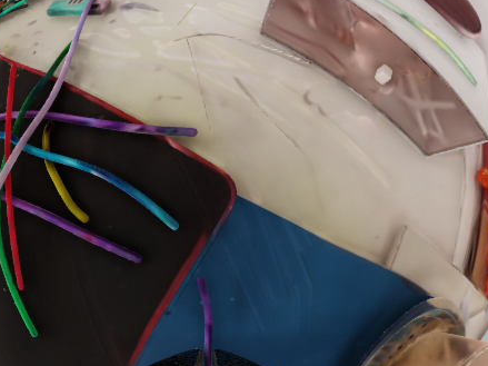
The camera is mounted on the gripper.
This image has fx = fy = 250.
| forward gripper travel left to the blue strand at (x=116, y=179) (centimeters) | 0.6 |
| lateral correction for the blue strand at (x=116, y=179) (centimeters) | left: 6.3 |
